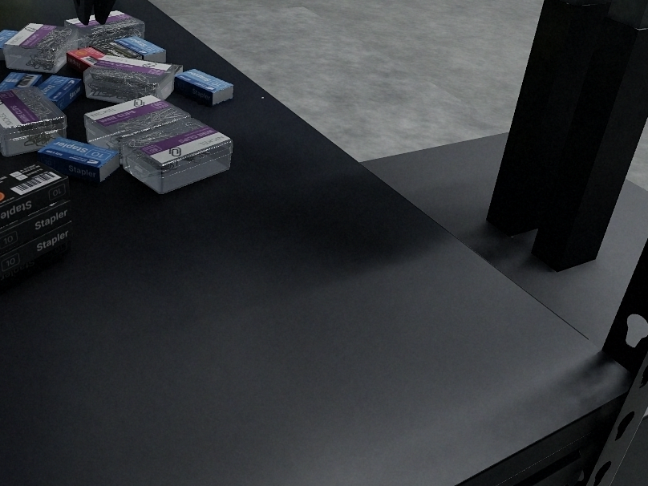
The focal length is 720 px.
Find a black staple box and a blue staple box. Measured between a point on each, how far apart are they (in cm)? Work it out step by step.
Black staple box: pixel (25, 255), depth ≈ 39.5 cm
Blue staple box: pixel (70, 153), depth ≈ 51.2 cm
Difference across the image ≈ 6.1 cm
Depth difference = 51.2 - 39.5 = 11.7 cm
Straight-line distance = √(difference across the image² + depth difference²) = √(6.1² + 11.7²) = 13.2 cm
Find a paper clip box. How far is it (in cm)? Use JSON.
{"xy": [106, 134], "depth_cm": 52.6}
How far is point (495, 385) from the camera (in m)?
0.366
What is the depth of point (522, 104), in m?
1.002
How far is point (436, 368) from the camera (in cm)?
37.3
